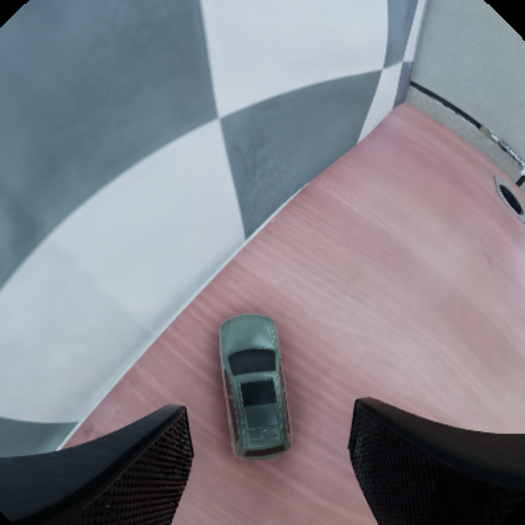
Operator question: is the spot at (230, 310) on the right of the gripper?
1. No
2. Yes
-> 1
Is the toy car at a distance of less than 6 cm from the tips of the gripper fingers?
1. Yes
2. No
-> 1
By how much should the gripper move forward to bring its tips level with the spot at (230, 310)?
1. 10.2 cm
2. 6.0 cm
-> 2
